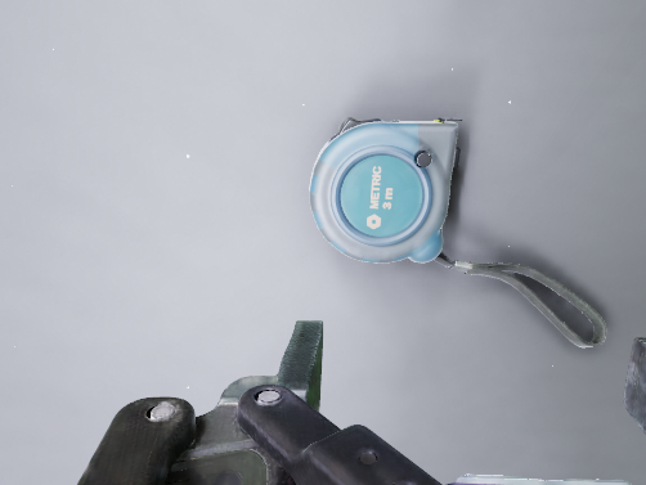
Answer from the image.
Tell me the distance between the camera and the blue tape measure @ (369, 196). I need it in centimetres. 23
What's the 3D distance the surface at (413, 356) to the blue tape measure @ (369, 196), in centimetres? 10
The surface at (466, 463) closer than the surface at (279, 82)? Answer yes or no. no
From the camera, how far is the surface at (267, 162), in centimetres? 26
